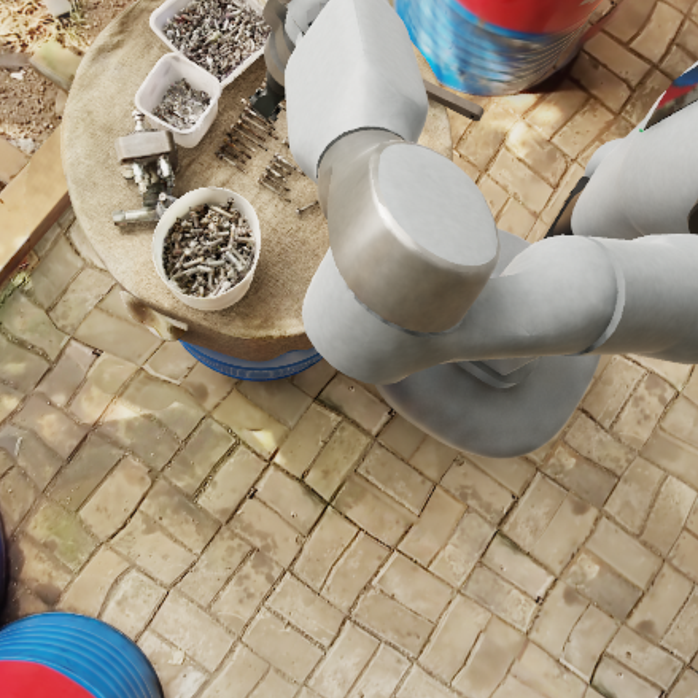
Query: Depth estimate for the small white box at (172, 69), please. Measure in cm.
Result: 90.5 centimetres.
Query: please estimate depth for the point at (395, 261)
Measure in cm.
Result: 32.3 centimetres.
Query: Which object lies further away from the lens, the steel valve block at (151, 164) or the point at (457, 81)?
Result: The point at (457, 81).
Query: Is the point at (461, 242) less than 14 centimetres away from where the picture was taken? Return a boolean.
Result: False
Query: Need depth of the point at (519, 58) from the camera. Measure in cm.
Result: 180.4 centimetres.
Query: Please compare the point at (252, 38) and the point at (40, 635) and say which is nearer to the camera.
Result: The point at (252, 38).
